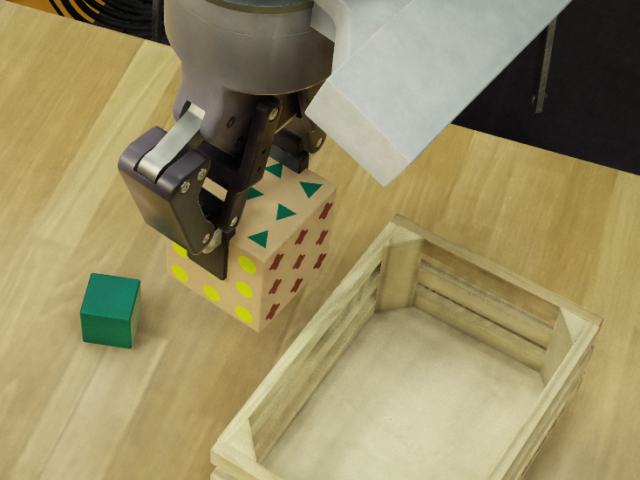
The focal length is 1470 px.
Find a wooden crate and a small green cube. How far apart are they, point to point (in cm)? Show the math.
Wooden crate: pixel (398, 370), depth: about 72.1 cm
Small green cube: pixel (113, 325), depth: about 71.8 cm
Difference across the image: about 14.1 cm
Depth difference = 72.1 - 71.8 = 0.3 cm
Total distance = sqrt(difference across the image^2 + depth difference^2) = sqrt(14.1^2 + 0.3^2) = 14.1 cm
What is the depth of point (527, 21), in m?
0.492
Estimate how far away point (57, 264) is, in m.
0.766
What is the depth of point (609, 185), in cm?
80.1
